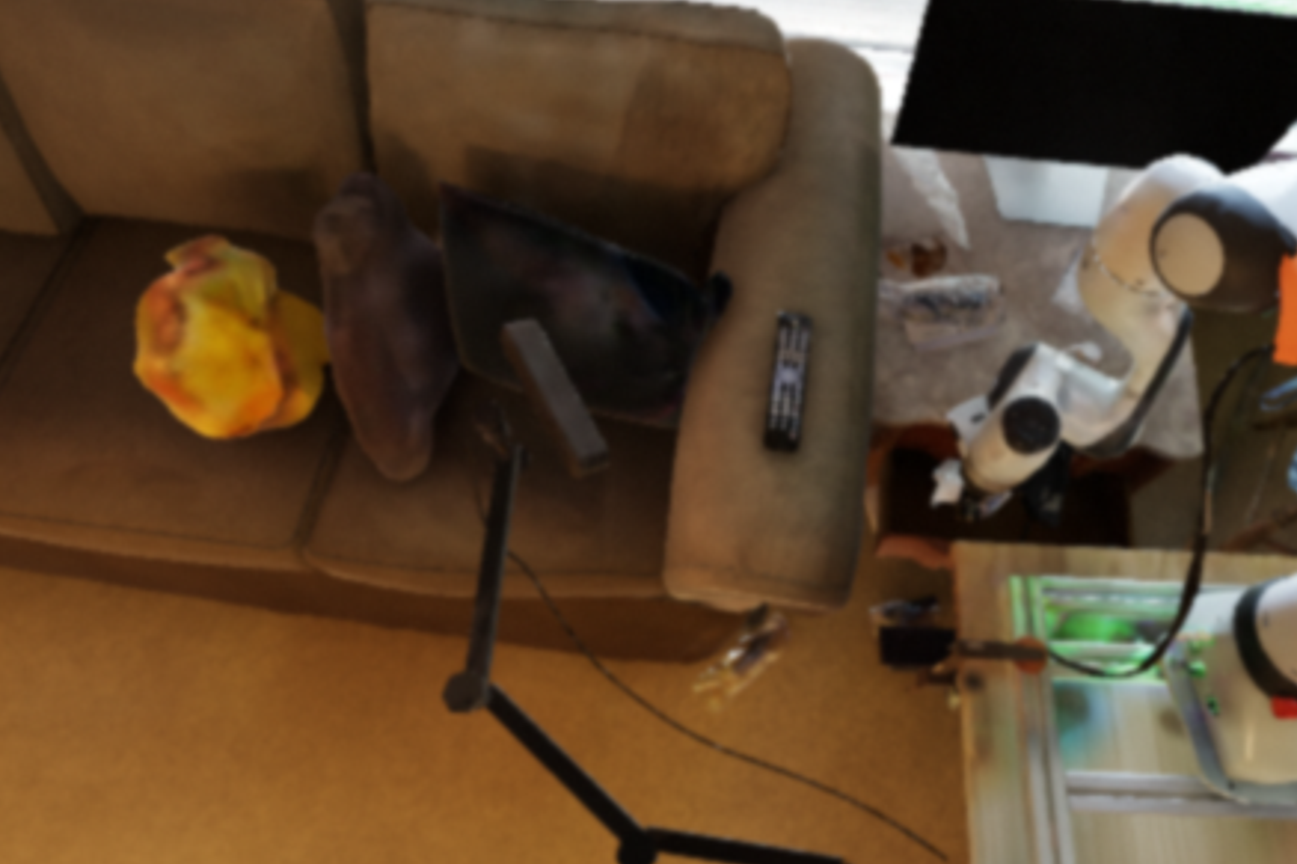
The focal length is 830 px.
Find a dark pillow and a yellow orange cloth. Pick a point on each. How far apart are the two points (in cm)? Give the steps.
Dark pillow: at (369, 268), depth ≈ 126.0 cm
Yellow orange cloth: at (227, 322), depth ≈ 122.7 cm
Offset across the image ≈ 21.2 cm
Depth offset = 126.0 − 122.7 = 3.3 cm
Total distance = √(offset across the image² + depth offset²) = √(21.2² + 3.3²) = 21.5 cm
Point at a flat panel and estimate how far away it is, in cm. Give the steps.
Location: (1250, 84)
Edges: (902, 93), (1290, 130)
Size in pixels = √((1290 − 902)² + (130 − 93)²) = 390 px
Physical size ≈ 61.1 cm
Distance from the camera = focal length × physical size / size in pixels = 830 × 61.1 / 390 = 130.0 cm
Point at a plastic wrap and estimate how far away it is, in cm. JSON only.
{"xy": [945, 194], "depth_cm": 146.4}
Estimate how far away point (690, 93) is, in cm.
126.9
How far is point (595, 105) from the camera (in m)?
1.27
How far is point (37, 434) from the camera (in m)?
1.40
